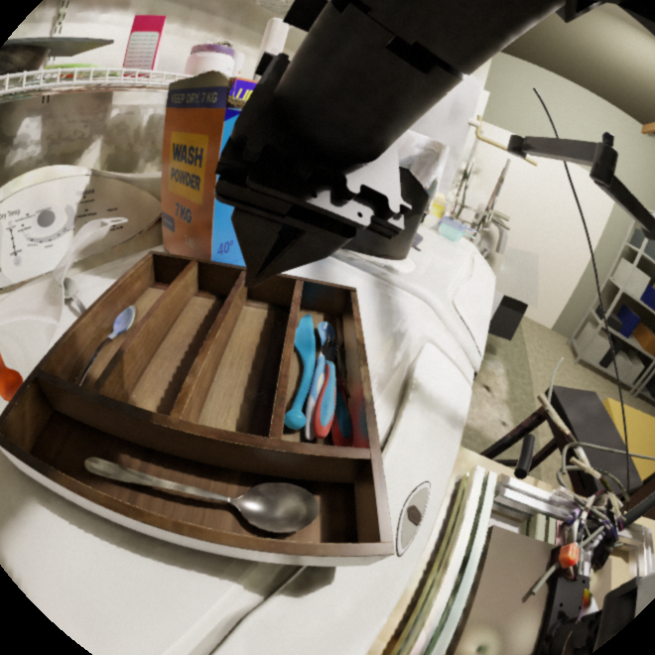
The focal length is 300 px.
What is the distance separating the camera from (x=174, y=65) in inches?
19.47

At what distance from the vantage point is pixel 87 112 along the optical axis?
0.391 metres

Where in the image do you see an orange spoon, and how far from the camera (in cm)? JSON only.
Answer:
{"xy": [16, 376], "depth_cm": 17.9}

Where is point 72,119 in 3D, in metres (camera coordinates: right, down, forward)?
(-0.595, -0.453, 0.369)

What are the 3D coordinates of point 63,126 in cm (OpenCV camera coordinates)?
(-60.9, -43.0, 35.7)

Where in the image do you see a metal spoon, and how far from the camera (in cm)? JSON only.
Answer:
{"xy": [271, 508], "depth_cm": 18.3}

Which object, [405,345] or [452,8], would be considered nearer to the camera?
[452,8]

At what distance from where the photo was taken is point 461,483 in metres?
0.351

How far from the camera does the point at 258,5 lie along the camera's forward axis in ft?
1.729

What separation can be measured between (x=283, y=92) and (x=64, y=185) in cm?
43.8

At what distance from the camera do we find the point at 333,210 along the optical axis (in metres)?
0.102

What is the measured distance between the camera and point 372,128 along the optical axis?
0.086 metres

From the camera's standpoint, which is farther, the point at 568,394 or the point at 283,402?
the point at 568,394

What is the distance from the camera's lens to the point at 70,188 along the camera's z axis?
0.287m

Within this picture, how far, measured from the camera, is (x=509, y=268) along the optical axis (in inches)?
63.12

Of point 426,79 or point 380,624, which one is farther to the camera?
point 380,624

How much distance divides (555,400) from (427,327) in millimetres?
666

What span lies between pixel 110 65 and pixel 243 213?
2.565 ft

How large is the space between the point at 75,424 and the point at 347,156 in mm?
282

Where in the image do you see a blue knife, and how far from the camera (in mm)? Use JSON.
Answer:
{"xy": [305, 333], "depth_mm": 346}
